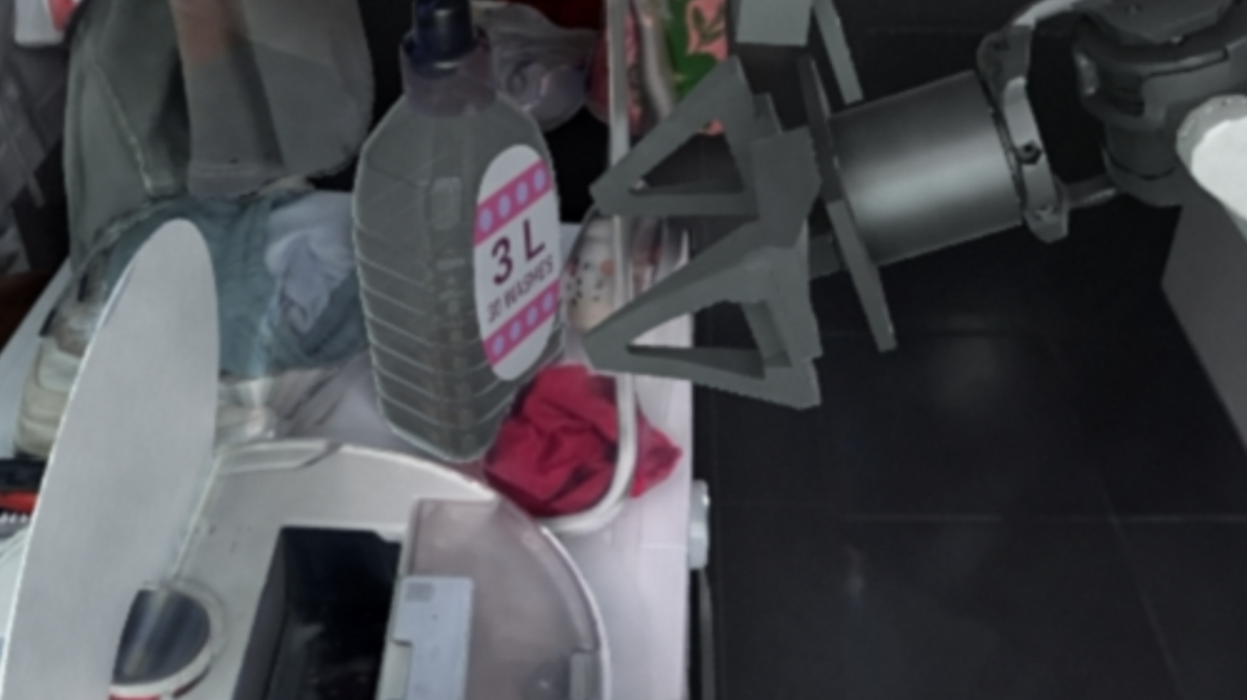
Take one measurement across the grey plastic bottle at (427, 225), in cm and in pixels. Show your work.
Real size ≈ 13.8 cm
Opposite edges: (352, 231), (559, 215)
Apparent size = √((559 - 352)² + (231 - 215)²) = 208 px
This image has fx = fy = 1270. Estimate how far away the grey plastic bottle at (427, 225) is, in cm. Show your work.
Depth = focal length × real size / apparent size = 1270 × 13.8 / 208 = 84.3 cm
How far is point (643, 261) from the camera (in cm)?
104.8
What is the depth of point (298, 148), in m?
0.862
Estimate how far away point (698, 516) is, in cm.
92.3
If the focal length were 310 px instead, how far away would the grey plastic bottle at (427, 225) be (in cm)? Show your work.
Depth = focal length × real size / apparent size = 310 × 13.8 / 208 = 20.6 cm
